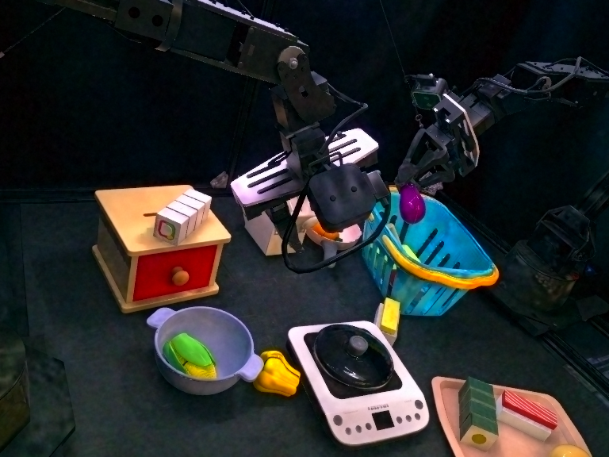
**Find the distance between the periwinkle blue pot at (231, 341) and the blue basket at (405, 276).
A. 21.0 cm B. 29.9 cm**
B

**the depth at the white stove at (367, 419)?
A. 61.7 cm B. 34.5 cm C. 110.1 cm**
A

**Distance from the white stove at (367, 419) to the wooden box at (143, 272)?
A. 96.2 cm B. 57.9 cm C. 159.7 cm D. 34.9 cm**
D

**Report the depth value at the white block strip at (176, 232).
A. 26.0 cm B. 65.0 cm C. 41.2 cm D. 102.7 cm**
B

**Estimate the real-world distance between the surface at (400, 299) and the dark pot lid at (356, 359).
A. 9.6 cm B. 19.2 cm**
B

**Distance of the wooden box at (143, 272) from the lens?
A. 34.5 cm B. 131.3 cm C. 67.2 cm**
C

**Give the depth of the dark pot lid at (356, 359) relative to the camera.
A. 67.0 cm B. 42.0 cm**
A

**How far is the periwinkle blue pot at (231, 341) from me, looking through this camera?
A. 24.5 cm B. 40.4 cm C. 14.8 cm D. 66.8 cm**
D

